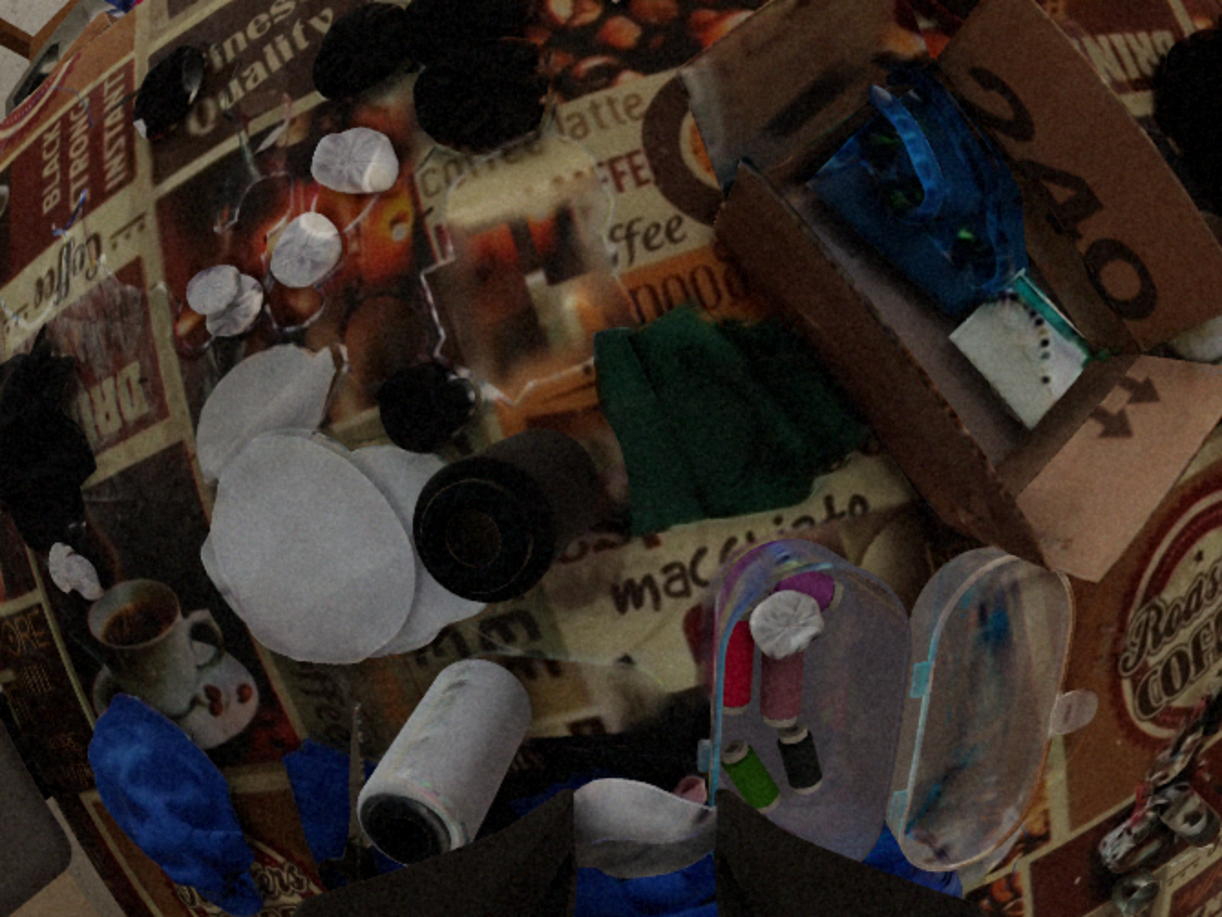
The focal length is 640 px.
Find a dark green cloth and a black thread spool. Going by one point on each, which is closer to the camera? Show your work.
Dark green cloth: at (751, 411), depth: about 25.9 cm
Black thread spool: at (464, 519), depth: about 19.7 cm
Compare the depths: 19.7 < 25.9
Closer: black thread spool
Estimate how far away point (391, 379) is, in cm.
25.7
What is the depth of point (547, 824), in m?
0.087
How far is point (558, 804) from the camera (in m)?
0.100
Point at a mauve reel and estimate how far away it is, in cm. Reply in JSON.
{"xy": [780, 673], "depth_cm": 24.7}
